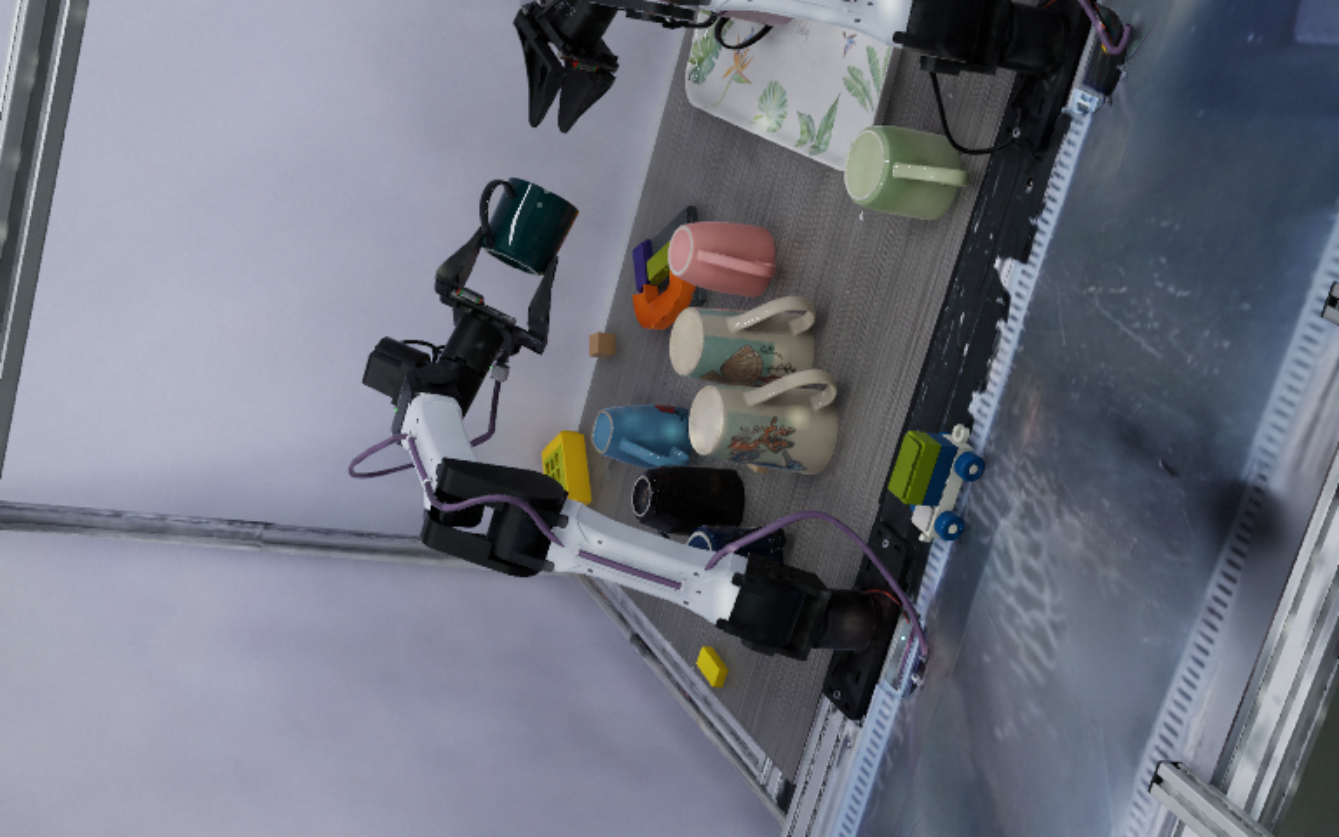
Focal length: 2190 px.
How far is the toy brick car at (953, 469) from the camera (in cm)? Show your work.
Actual size ≈ 12.3 cm
Edge pixels: (928, 542), (967, 429)
Apparent size = √((967 - 928)² + (542 - 429)²) = 120 px
Distance = focal length · actual size / apparent size = 2190 · 12.3 / 120 = 224.5 cm
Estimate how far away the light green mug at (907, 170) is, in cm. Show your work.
Actual size ≈ 8.7 cm
Edge pixels: (899, 215), (915, 129)
Apparent size = √((915 - 899)² + (215 - 129)²) = 87 px
Distance = focal length · actual size / apparent size = 2190 · 8.7 / 87 = 219.0 cm
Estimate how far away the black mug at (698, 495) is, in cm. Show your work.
Actual size ≈ 12.9 cm
Edge pixels: (633, 507), (744, 488)
Apparent size = √((744 - 633)² + (507 - 488)²) = 113 px
Distance = focal length · actual size / apparent size = 2190 · 12.9 / 113 = 250.0 cm
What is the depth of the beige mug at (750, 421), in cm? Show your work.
Actual size ≈ 16.0 cm
Edge pixels: (689, 421), (838, 421)
Apparent size = 838 - 689 = 149 px
Distance = focal length · actual size / apparent size = 2190 · 16.0 / 149 = 235.2 cm
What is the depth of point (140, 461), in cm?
270.9
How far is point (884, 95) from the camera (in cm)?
231.2
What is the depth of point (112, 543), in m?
2.687
